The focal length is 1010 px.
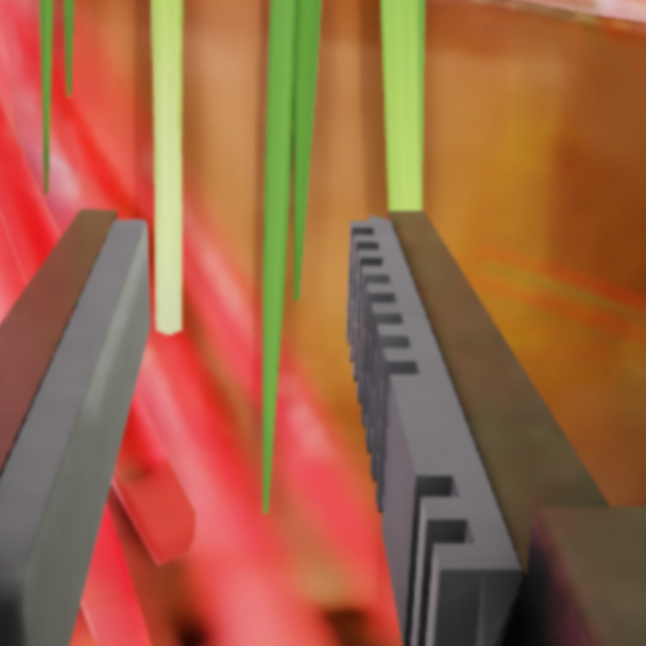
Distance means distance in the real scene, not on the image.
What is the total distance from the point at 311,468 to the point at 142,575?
4.5cm

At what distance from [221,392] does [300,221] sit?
0.042 metres

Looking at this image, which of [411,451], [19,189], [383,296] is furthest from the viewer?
[19,189]

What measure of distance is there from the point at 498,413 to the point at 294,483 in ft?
0.549

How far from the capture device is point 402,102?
21.3cm

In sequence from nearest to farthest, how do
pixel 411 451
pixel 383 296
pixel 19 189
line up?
1. pixel 411 451
2. pixel 383 296
3. pixel 19 189

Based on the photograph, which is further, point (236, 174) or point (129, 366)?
point (236, 174)

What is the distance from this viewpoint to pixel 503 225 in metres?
0.221

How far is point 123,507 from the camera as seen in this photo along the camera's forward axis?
223mm

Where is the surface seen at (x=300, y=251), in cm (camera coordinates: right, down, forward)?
(-0.5, -1.5, 21.5)

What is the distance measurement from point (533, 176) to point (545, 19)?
0.034 metres

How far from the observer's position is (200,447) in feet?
0.730

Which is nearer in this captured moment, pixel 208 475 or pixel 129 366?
pixel 129 366

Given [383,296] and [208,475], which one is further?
[208,475]

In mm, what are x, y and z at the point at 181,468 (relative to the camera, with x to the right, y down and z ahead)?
(-31, 32, 223)

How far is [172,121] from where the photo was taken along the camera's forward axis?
20.9 cm

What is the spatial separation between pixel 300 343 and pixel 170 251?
0.035 m

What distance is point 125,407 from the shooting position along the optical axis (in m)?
0.081

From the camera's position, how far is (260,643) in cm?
22.9

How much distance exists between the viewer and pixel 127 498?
0.219 metres

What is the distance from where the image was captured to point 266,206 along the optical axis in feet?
0.705

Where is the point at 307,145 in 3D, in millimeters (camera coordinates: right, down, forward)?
(-3, -38, 213)

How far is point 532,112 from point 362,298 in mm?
148
